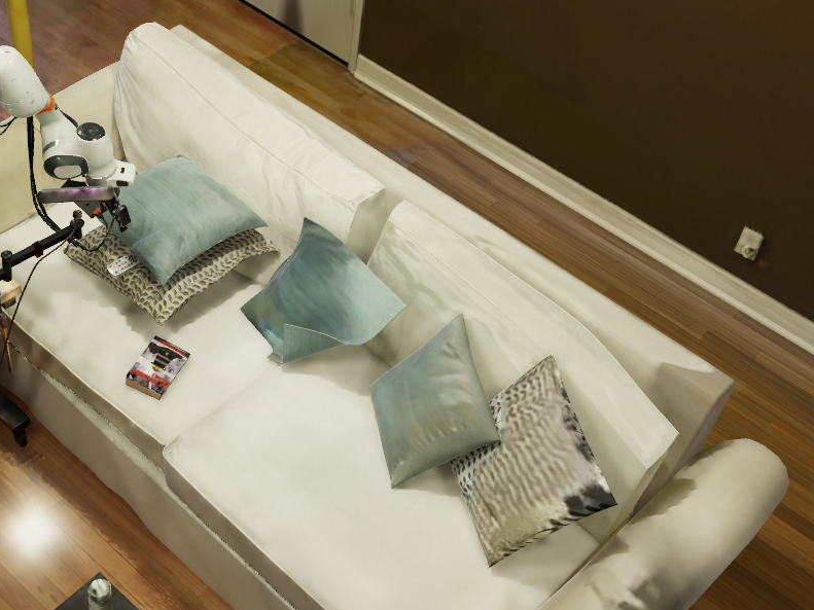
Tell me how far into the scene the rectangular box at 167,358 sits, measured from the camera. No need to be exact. 3.4 m.
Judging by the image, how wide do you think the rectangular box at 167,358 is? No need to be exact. 0.1 m.
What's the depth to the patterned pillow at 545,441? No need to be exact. 3.0 m.
